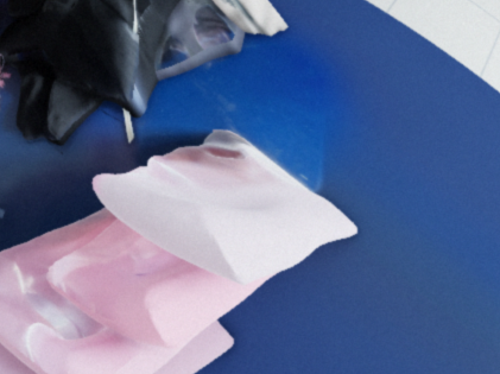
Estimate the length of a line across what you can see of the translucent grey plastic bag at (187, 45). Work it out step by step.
Physical size ≈ 13.0 cm
Edges: (156, 74), (223, 13)
Size in the image = sqrt((223 - 156)^2 + (74 - 13)^2) = 91 px
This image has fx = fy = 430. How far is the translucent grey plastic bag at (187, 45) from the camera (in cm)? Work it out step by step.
Depth = focal length * physical size / size in the image = 430 * 13.0 / 91 = 61.4 cm
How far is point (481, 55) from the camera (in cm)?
146.0
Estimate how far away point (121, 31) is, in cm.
54.4
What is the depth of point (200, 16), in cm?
58.0
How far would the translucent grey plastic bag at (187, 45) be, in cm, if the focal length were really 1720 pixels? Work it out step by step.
Depth = focal length * physical size / size in the image = 1720 * 13.0 / 91 = 245.7 cm
